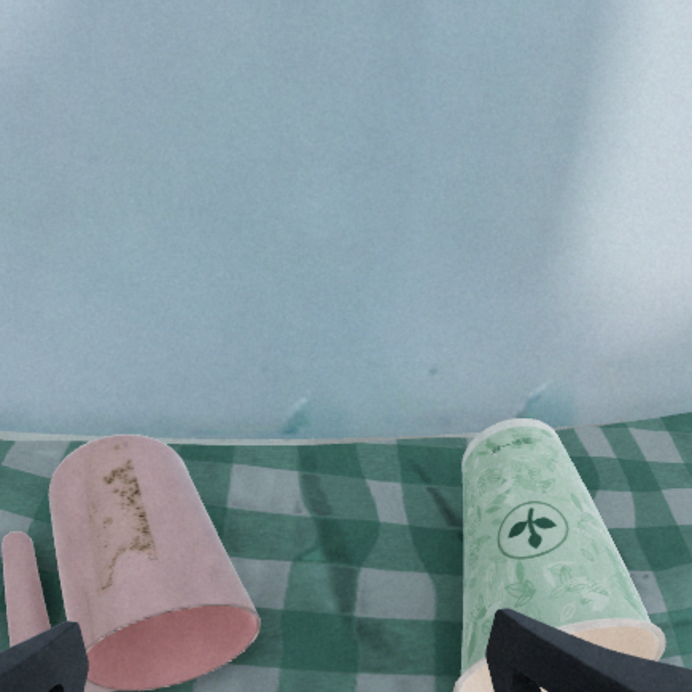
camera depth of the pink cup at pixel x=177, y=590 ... 6.5 in.
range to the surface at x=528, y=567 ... 7.6 in.
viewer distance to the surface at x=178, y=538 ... 7.4 in.
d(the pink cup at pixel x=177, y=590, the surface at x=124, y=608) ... 0.8 in.
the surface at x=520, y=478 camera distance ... 9.4 in.
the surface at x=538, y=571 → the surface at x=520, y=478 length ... 2.3 in.
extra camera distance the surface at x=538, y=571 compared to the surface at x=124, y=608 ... 1.2 in.
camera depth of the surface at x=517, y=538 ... 8.2 in.
